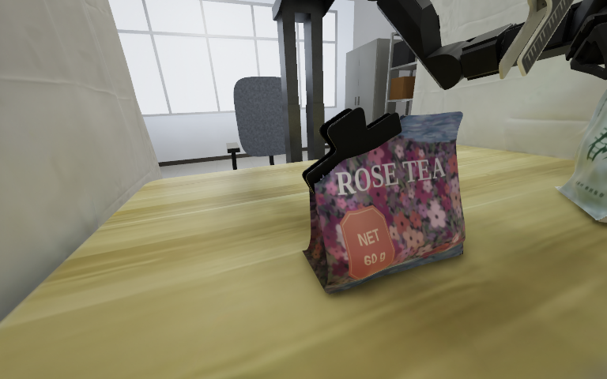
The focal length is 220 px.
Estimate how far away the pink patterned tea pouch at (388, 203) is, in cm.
21.1
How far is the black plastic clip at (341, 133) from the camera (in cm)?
18.6
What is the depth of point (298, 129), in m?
0.792
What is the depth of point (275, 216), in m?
0.330
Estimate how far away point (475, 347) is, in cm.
14.3
